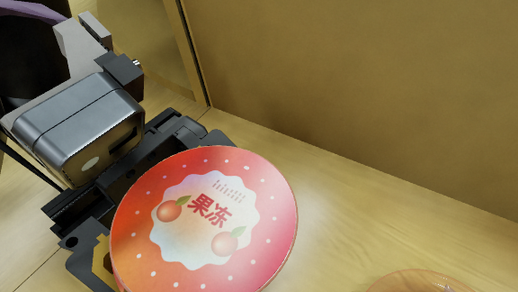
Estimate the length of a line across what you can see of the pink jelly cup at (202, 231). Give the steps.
Actual size ≈ 8.6 cm
Endpoints: (109, 250), (297, 212)
Size in the image = √((297 - 109)² + (250 - 212)²) = 192 px
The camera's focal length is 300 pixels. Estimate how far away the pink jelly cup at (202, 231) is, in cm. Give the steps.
Distance from the camera = focal length × actual size / size in the image = 300 × 8.6 / 192 = 13.4 cm
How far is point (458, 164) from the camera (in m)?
0.214
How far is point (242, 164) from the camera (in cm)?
15.9
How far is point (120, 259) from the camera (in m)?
0.130
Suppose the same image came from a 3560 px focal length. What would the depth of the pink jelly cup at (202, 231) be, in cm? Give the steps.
Distance from the camera = focal length × actual size / size in the image = 3560 × 8.6 / 192 = 159.5 cm
